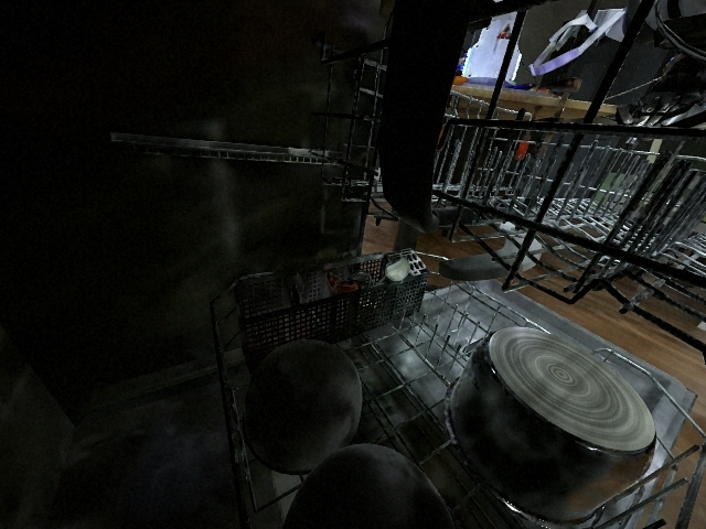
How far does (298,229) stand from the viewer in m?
0.504

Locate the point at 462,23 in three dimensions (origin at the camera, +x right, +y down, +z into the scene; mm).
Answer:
(66, -144, 153)

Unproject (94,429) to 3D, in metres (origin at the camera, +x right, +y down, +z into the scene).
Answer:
(-0.467, 0.298, 0.460)

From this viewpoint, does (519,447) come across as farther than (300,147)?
No

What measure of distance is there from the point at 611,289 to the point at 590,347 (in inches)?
33.53

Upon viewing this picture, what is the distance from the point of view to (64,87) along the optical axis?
0.917 feet

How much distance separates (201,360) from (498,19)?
1.178m

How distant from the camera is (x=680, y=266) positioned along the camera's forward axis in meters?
0.223

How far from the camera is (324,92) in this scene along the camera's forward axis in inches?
16.32

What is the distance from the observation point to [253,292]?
0.486 meters

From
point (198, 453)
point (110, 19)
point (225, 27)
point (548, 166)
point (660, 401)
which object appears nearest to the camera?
point (548, 166)

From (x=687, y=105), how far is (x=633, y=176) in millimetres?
199

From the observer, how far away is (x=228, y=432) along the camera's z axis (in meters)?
0.239

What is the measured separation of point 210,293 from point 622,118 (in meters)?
0.851

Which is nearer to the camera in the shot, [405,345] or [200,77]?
[200,77]

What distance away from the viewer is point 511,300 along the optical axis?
0.924 meters

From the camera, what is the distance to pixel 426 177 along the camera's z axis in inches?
7.77
